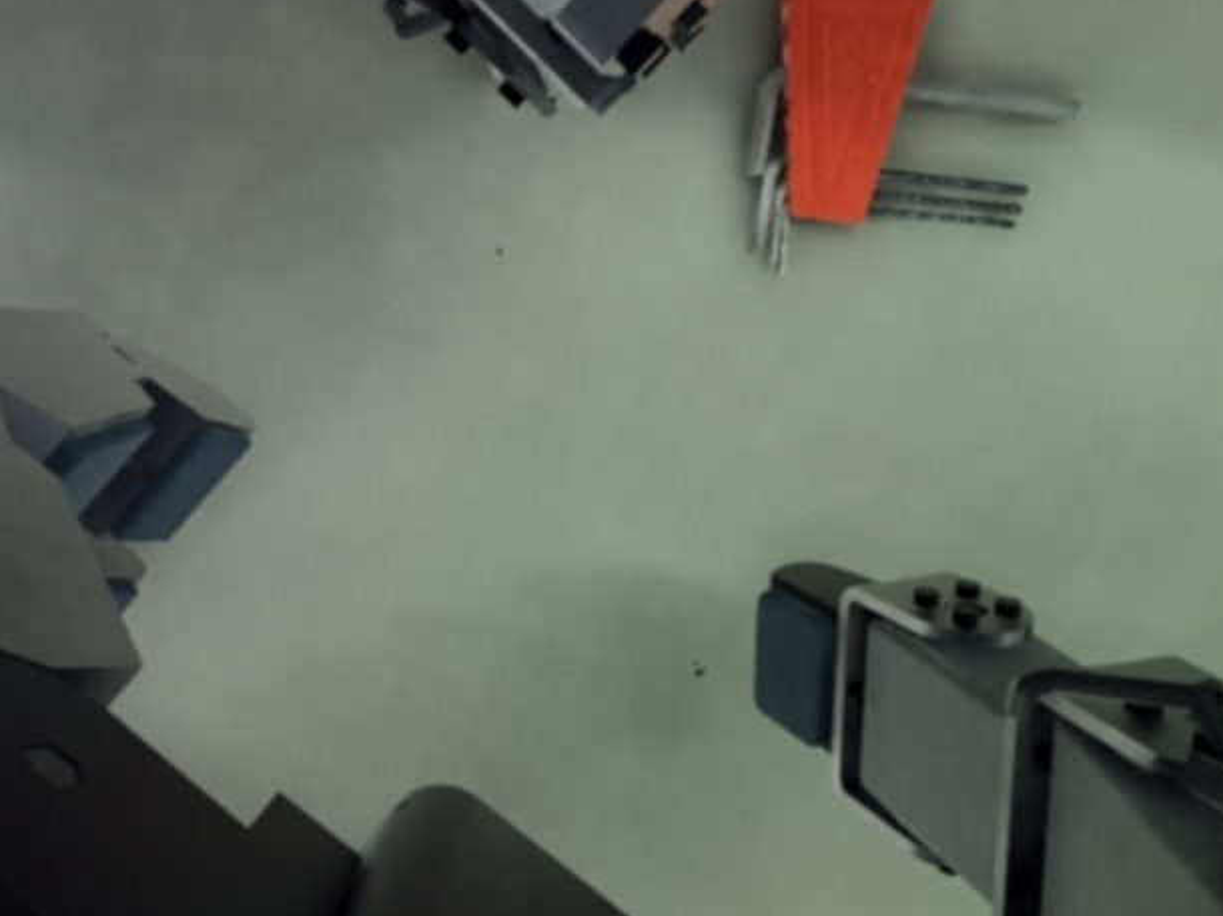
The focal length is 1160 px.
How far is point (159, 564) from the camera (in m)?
0.25
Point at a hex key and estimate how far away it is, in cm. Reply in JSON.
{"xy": [1069, 109], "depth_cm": 23.7}
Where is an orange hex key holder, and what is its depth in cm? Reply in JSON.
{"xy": [845, 81], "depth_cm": 23.3}
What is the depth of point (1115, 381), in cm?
24.6
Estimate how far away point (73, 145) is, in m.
0.24
